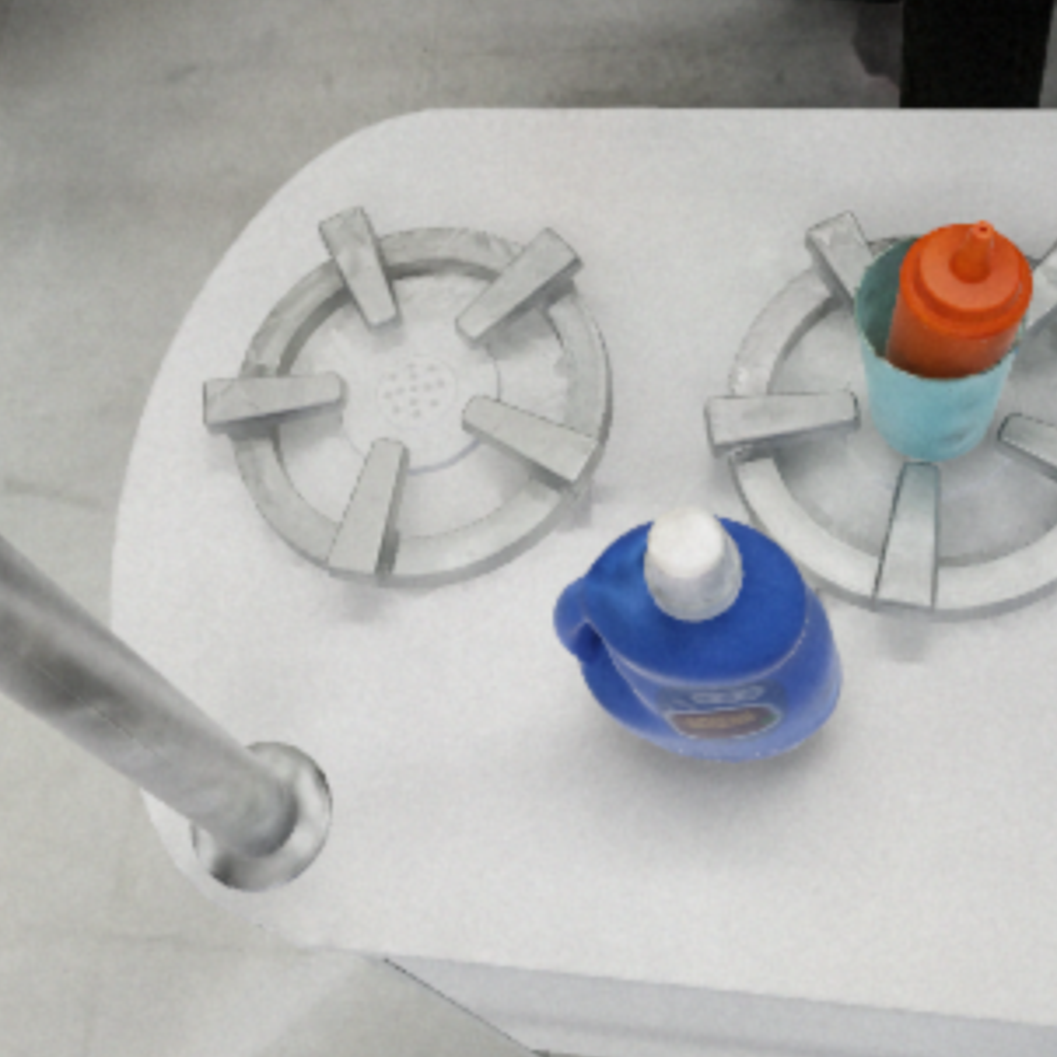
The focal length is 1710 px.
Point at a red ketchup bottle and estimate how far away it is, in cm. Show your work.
Location: (981, 295)
Opposite edges: (899, 289), (1025, 313)
Span in pixels = √((1025 − 899)² + (313 − 289)²) = 128 px
Real span ≈ 3.4 cm
Distance = focal length × real span ÷ span in pixels = 1710 × 3.4 ÷ 128 = 45.4 cm
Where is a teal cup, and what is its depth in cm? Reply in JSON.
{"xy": [901, 418], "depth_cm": 50.8}
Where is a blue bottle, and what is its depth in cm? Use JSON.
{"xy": [684, 691], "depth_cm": 45.0}
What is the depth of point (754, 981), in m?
0.481
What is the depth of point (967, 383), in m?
0.474
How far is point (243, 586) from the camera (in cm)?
56.6
